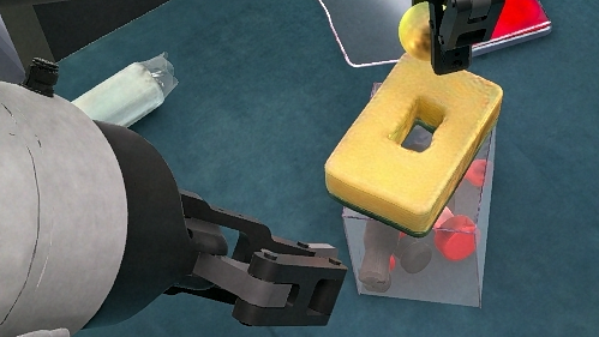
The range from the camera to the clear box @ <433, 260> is 70.1 cm.
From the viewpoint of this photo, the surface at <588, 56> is 85.3 cm away.
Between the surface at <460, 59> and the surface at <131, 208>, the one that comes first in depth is the surface at <131, 208>.
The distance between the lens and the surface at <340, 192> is 68.0 cm.
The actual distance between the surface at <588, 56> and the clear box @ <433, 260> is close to 24.7 cm.
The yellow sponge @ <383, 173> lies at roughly 66.4 cm from the camera.
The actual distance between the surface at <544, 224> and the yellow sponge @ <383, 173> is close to 15.6 cm.
